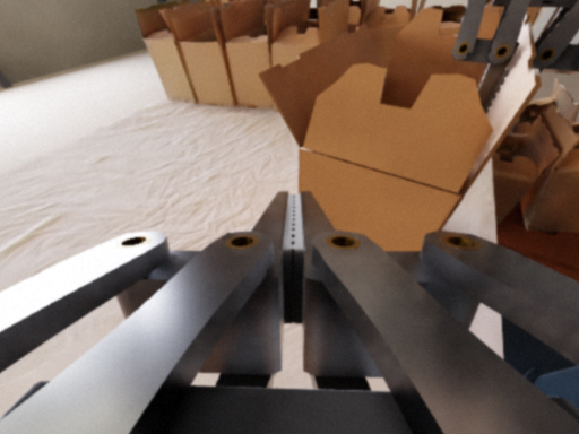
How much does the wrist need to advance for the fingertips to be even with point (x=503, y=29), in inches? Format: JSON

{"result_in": 3.1}

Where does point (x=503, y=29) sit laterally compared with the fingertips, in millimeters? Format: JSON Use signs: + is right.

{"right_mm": 117}

